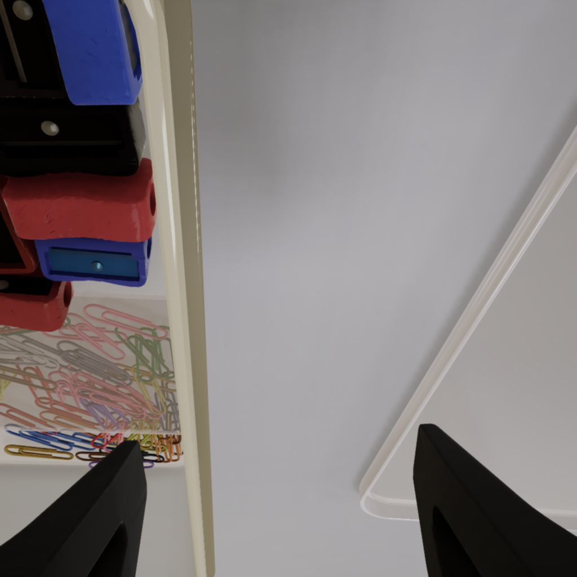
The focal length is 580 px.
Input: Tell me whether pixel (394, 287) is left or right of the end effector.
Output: Right.
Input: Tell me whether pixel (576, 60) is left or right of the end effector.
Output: Right.
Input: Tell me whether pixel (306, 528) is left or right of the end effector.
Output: Right.
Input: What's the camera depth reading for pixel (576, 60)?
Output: ~13.3 cm.
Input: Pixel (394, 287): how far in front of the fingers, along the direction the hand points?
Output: ~7.8 cm.
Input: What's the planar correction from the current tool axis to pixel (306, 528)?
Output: Right 1.3 cm, down 18.9 cm.
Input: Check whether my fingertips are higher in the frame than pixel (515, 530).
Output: Yes.
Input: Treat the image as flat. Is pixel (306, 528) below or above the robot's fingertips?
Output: Below.
